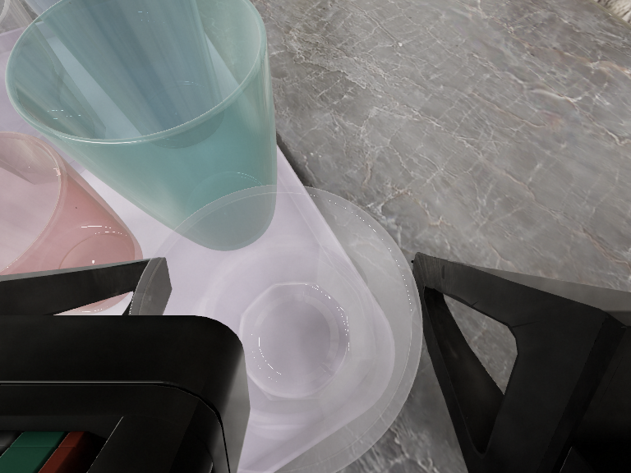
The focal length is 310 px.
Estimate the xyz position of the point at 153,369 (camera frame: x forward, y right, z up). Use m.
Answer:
(0.030, -0.016, -0.013)

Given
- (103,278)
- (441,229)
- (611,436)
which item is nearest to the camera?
(611,436)

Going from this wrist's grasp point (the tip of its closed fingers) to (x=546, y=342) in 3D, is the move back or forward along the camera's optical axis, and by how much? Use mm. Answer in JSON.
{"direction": "back", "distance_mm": 67}

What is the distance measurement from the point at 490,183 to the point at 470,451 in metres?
0.186

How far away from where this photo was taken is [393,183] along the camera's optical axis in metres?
0.216

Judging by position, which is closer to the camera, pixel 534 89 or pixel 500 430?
pixel 500 430

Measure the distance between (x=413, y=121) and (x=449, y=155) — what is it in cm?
3.9

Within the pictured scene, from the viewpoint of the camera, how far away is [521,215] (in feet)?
0.674

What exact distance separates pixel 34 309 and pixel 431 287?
0.099 meters

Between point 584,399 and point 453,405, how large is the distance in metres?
0.047

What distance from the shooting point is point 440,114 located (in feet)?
0.791

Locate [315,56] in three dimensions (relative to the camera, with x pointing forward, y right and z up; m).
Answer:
(0.268, 0.000, 0.158)

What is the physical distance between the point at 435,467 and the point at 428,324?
0.328 ft

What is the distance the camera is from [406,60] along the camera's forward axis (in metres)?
0.265

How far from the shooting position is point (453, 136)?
23.2cm

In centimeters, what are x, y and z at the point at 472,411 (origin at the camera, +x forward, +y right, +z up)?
(8.1, 4.1, -4.6)

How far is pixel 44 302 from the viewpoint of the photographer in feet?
0.217

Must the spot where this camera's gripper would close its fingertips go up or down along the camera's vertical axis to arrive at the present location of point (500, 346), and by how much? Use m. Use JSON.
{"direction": "down", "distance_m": 0.047}

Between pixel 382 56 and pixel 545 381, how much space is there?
0.283m

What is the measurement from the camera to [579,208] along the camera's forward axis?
20.7 centimetres

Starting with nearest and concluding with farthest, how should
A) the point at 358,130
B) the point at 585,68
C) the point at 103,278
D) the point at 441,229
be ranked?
the point at 103,278
the point at 441,229
the point at 358,130
the point at 585,68

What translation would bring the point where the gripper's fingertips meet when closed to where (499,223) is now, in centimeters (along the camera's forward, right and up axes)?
(8.5, 13.3, 2.4)

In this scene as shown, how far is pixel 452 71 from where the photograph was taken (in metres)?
0.260

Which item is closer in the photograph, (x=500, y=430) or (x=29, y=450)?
(x=29, y=450)

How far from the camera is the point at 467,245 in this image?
19.7cm

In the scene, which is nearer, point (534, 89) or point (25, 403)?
point (25, 403)

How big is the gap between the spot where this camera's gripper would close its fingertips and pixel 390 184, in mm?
127
